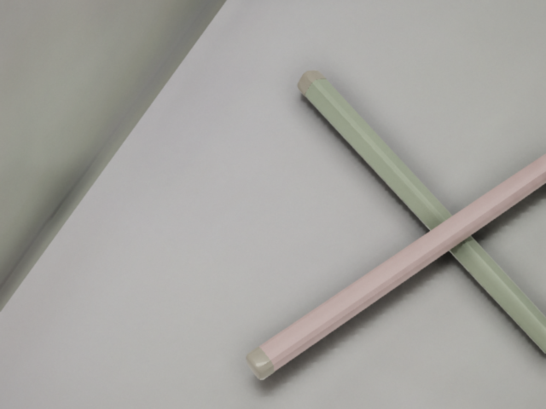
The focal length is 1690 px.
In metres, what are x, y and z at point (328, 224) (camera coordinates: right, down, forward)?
(0.016, 0.006, 0.476)

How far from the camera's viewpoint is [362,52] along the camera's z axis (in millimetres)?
503

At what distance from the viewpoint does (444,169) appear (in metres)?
0.481

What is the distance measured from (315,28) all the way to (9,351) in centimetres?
13.3

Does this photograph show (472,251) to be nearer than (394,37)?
Yes

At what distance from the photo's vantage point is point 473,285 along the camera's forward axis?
18.20 inches

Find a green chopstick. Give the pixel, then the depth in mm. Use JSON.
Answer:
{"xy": [423, 204], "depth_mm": 466}

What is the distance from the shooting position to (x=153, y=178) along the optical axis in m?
0.489

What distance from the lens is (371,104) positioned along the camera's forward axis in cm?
49.4

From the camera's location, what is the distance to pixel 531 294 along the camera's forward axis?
1.507 ft

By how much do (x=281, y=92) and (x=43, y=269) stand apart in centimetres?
8.7

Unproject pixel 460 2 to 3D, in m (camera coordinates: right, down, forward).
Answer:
(0.056, -0.061, 0.509)

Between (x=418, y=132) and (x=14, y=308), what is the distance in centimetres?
12.5

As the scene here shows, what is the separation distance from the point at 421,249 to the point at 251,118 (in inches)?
2.92

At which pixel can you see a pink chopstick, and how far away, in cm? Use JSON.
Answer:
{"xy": [358, 300], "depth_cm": 44.5}

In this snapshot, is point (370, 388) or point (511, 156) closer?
point (370, 388)

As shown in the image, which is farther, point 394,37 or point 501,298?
point 394,37

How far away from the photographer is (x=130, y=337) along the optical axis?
465 mm

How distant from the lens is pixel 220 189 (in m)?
0.485
